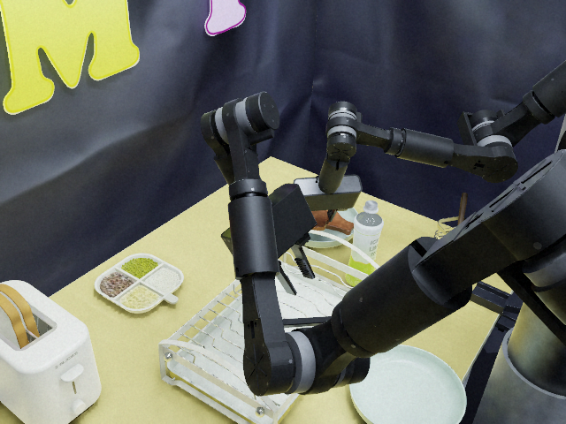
Q1. Tell me: the white dish rack near column 261, row 412 or the white divided tray near column 125, row 285, which is nearer the camera?
A1. the white dish rack

Q2. What's the 3D distance the white dish rack near column 261, row 412 to the bread slice near column 5, row 291?
A2. 0.446 metres

Q3. How far does the point at column 202, row 284 lie from the point of view of this shot?
A3. 1.307 metres

